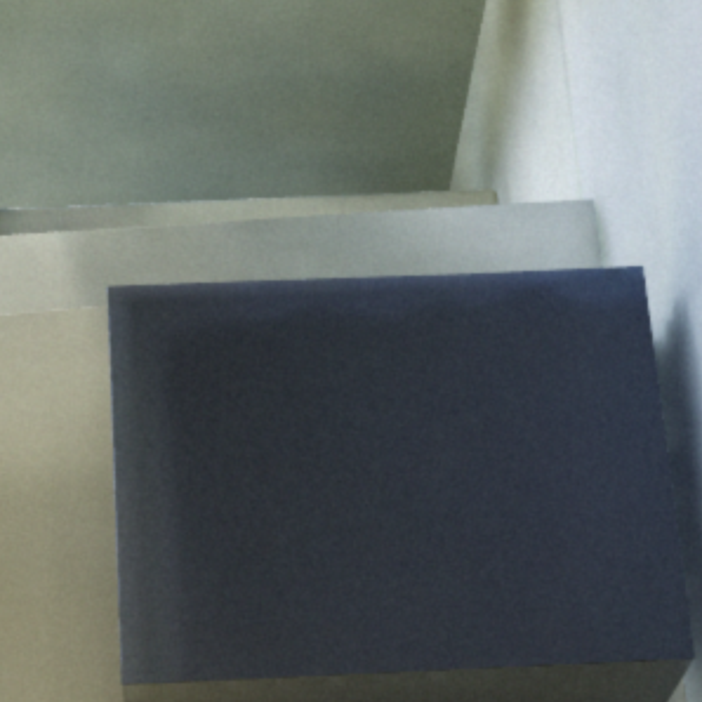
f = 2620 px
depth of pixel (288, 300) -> 1.33 m
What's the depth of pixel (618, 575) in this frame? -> 1.28 m
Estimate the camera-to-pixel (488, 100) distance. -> 2.05 m
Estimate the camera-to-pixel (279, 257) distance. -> 1.55 m
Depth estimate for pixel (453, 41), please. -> 2.09 m
